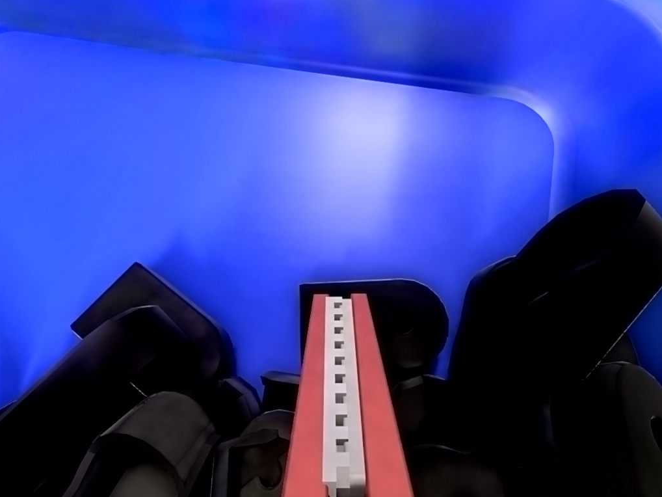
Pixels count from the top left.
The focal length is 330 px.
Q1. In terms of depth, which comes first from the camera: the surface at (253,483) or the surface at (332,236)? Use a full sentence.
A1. Of the surface at (253,483) and the surface at (332,236), the one in front from the camera's view is the surface at (253,483).

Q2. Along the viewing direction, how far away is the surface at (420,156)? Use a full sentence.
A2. In this image, the depth of the surface at (420,156) is roughly 12.8 centimeters.

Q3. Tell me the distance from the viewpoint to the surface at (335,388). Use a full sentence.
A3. In camera coordinates, the surface at (335,388) has a depth of 6.0 centimeters.

